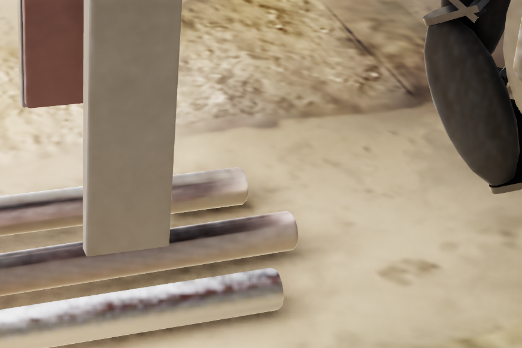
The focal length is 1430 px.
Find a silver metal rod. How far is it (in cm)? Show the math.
Location: (156, 309)
Opposite edges: (90, 295), (97, 339)
Span in pixels = sqrt((97 - 90)^2 + (339 - 295)^2) = 45 px
Real span: about 1.2 cm
Distance = focal length * real span / span in pixels = 1430 * 1.2 / 45 = 38.1 cm
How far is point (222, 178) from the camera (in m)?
0.463
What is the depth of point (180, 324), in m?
0.406
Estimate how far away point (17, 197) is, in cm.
44.5
